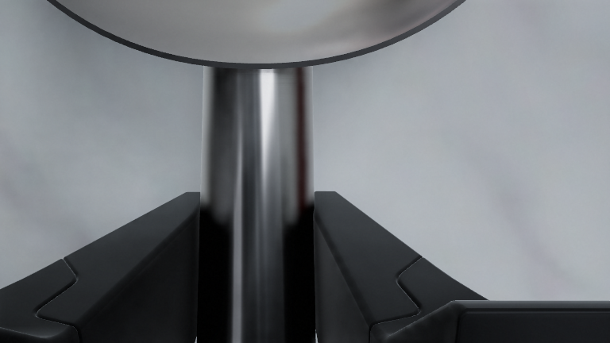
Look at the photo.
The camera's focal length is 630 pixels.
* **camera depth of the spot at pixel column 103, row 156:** 6.4 inches
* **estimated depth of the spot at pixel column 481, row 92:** 6.7 inches
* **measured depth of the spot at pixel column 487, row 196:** 7.0 inches
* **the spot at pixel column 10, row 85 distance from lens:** 6.2 inches
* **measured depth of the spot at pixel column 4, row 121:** 6.2 inches
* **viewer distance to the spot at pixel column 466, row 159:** 6.9 inches
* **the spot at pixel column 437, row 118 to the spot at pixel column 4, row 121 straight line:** 4.5 inches
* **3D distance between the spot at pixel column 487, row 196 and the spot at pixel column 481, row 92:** 1.2 inches
